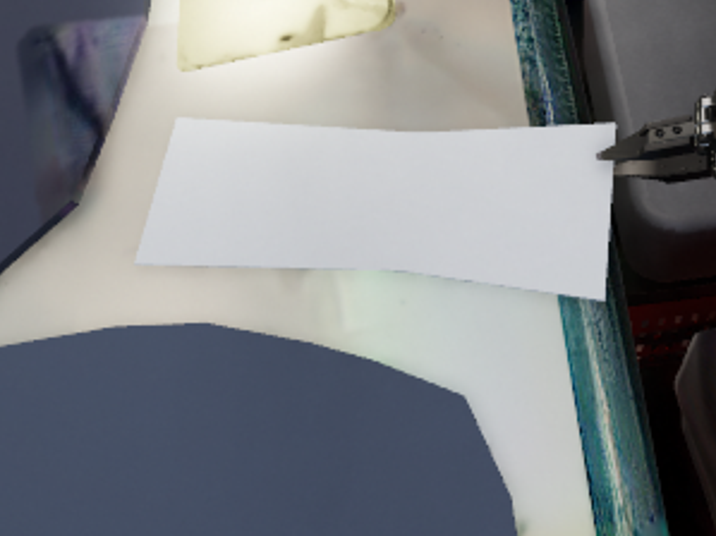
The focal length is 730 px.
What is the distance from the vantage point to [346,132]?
530mm

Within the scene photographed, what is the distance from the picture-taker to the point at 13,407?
52.1 centimetres

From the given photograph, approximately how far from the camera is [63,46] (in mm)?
630

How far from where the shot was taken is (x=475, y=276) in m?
0.464

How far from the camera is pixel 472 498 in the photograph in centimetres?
41.5

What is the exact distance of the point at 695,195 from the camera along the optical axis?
0.910 m

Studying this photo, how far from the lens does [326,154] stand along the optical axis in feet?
1.732

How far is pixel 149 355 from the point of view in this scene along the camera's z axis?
1.662 feet
